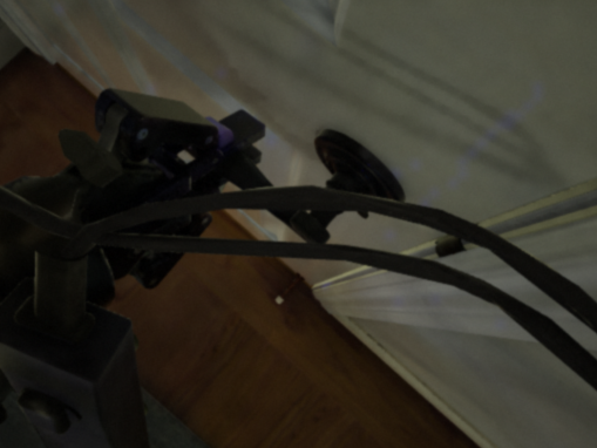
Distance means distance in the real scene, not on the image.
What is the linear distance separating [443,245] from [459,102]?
0.440ft

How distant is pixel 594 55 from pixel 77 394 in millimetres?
165

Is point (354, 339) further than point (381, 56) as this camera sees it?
Yes

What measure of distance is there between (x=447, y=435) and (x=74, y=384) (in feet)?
3.90

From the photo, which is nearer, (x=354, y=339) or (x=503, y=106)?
(x=503, y=106)

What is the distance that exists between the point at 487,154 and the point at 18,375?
0.585 feet

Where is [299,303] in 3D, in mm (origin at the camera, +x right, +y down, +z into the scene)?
(3, 182, 1203)

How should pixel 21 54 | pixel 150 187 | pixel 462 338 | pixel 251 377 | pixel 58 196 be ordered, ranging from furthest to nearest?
pixel 21 54, pixel 251 377, pixel 462 338, pixel 150 187, pixel 58 196

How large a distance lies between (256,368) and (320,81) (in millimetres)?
1005

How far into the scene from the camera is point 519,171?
7.68 inches

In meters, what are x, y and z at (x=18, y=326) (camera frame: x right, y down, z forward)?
(-0.079, 0.029, 0.147)

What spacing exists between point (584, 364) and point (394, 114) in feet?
0.43

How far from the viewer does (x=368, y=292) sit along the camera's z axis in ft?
1.96

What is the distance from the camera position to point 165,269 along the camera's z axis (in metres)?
0.32

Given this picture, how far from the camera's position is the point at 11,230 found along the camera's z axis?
0.697ft

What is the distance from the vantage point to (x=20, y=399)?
0.16 m

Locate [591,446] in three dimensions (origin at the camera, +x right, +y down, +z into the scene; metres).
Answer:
(0.258, 0.196, 0.461)

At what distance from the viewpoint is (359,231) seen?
445 millimetres

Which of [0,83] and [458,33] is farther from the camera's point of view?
[0,83]

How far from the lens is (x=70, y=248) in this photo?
0.14m

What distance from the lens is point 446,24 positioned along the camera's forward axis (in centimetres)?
15.8

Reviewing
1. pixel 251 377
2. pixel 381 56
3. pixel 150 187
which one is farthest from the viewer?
pixel 251 377

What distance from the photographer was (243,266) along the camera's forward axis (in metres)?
1.21
